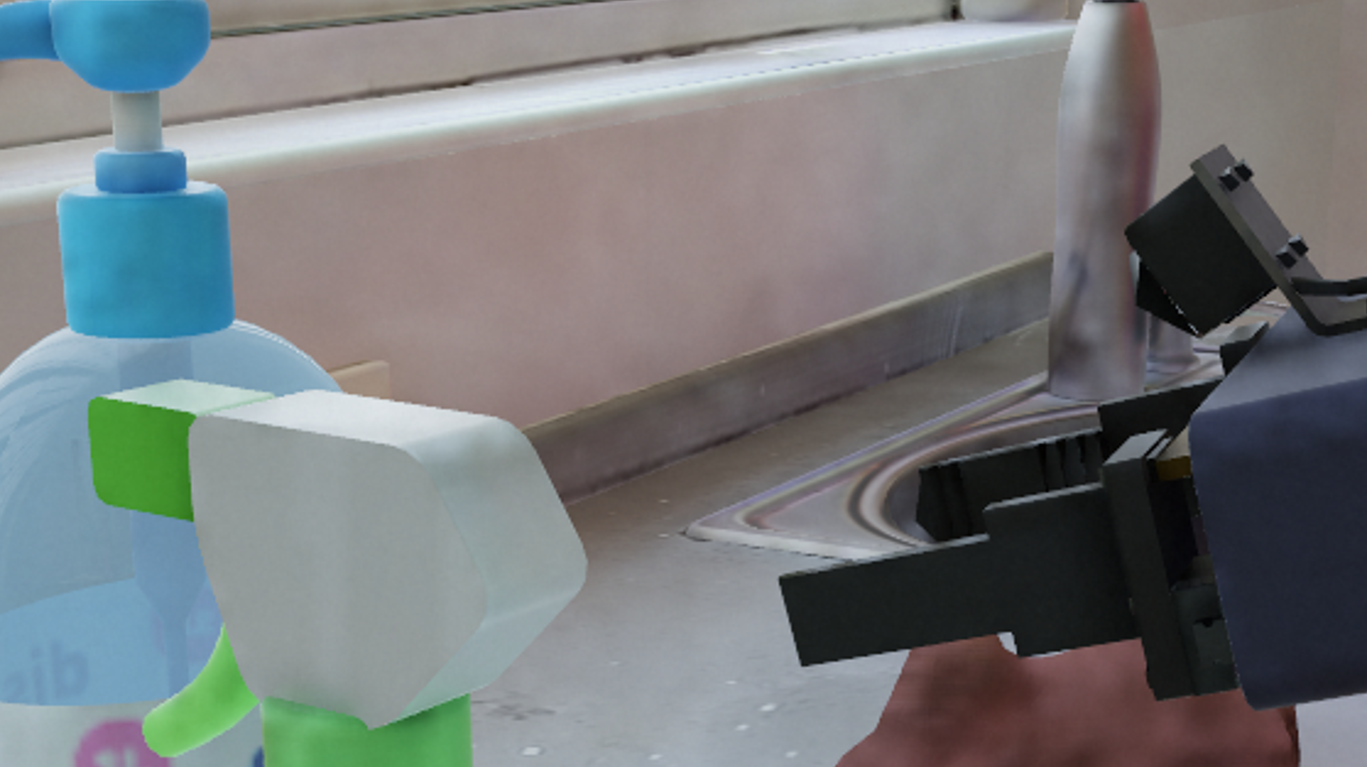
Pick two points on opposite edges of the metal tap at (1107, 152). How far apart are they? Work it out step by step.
Actual size ≈ 21.8 cm
Edges: (1098, 399), (1113, 0)
Size in the image = √((1113 - 1098)² + (399 - 0)²) = 399 px
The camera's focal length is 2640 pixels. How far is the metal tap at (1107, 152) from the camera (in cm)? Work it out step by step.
Distance = focal length · actual size / size in the image = 2640 · 21.8 / 399 = 144.2 cm
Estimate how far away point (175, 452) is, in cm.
42.2
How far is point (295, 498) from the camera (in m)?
0.41
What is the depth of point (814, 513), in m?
1.25
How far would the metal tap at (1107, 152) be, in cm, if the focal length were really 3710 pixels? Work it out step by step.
Distance = focal length · actual size / size in the image = 3710 · 21.8 / 399 = 202.7 cm
